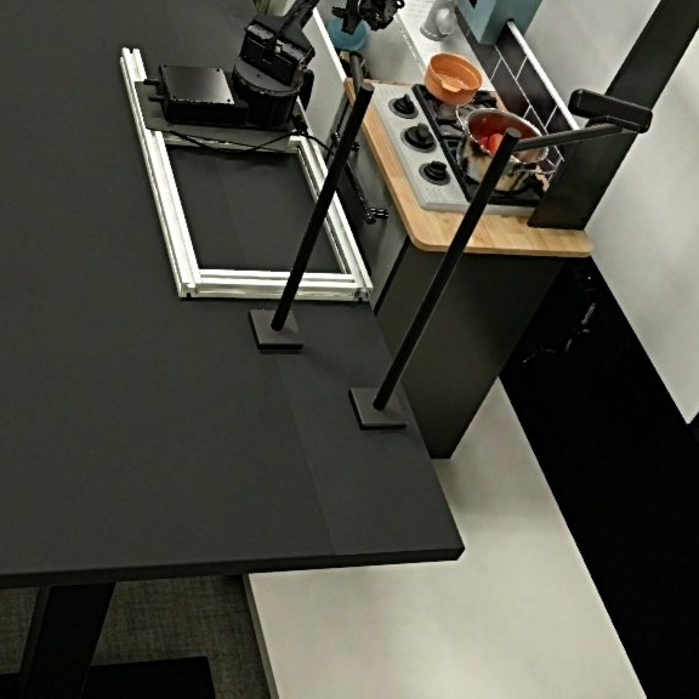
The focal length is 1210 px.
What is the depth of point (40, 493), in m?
1.256
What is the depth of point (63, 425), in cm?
132.5
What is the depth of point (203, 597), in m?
1.904
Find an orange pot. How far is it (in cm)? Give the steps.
Pixel: (442, 78)
Endpoints: (427, 65), (477, 90)
Apparent size = sqrt((477 - 427)^2 + (90 - 65)^2) = 56 px
Real size ≈ 8.8 cm
Depth = focal length * real size / apparent size = 1210 * 8.8 / 56 = 190.1 cm
